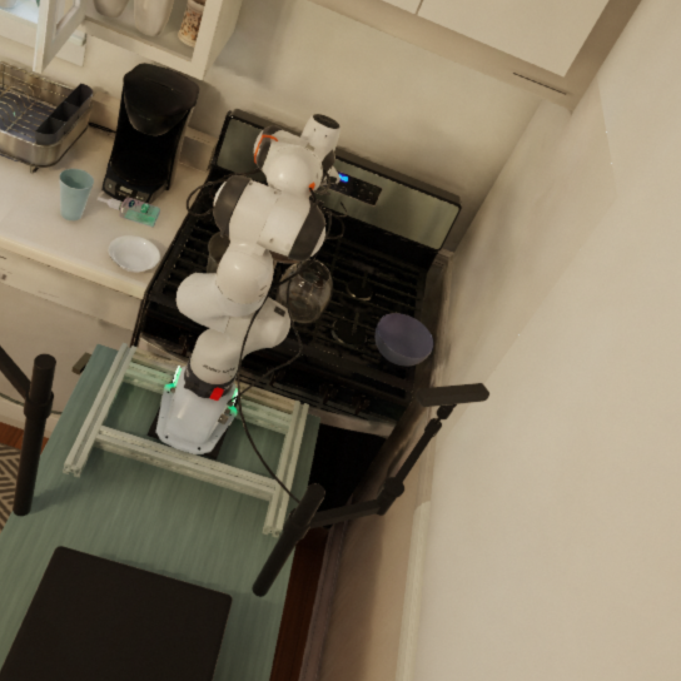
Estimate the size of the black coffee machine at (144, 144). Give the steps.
Actual size ≈ 39.0 cm
Edges: (130, 197), (165, 68)
Size in the image = sqrt((165 - 130)^2 + (197 - 68)^2) = 134 px
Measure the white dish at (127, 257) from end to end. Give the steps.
Actual size ≈ 13.5 cm
Edges: (109, 253), (159, 253)
Size in the image = 159 - 109 = 50 px
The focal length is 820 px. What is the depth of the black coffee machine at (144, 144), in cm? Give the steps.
Distance from the camera = focal length * actual size / size in the image = 820 * 39.0 / 134 = 238.7 cm
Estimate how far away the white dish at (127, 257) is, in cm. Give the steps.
Distance from the camera = focal length * actual size / size in the image = 820 * 13.5 / 50 = 221.4 cm
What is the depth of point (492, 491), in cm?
164.2
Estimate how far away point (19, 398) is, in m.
2.595
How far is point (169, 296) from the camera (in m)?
2.227
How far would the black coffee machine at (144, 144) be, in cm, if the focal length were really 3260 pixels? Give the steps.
Distance from the camera = focal length * actual size / size in the image = 3260 * 39.0 / 134 = 948.8 cm
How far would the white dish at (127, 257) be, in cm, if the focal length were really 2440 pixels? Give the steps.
Distance from the camera = focal length * actual size / size in the image = 2440 * 13.5 / 50 = 658.8 cm
